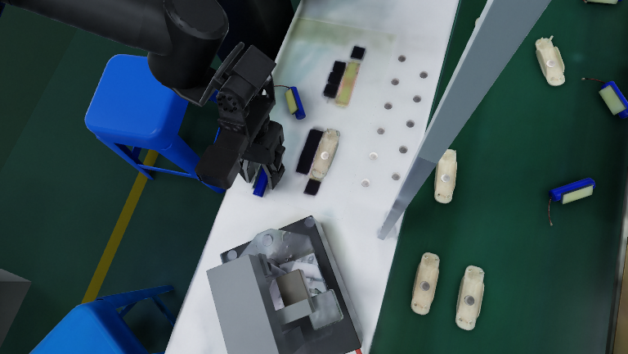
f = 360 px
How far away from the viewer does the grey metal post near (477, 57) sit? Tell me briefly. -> About 114mm from the camera.
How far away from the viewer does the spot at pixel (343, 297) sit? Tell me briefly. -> About 525mm from the camera.
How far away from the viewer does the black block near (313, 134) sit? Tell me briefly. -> About 679mm from the camera.
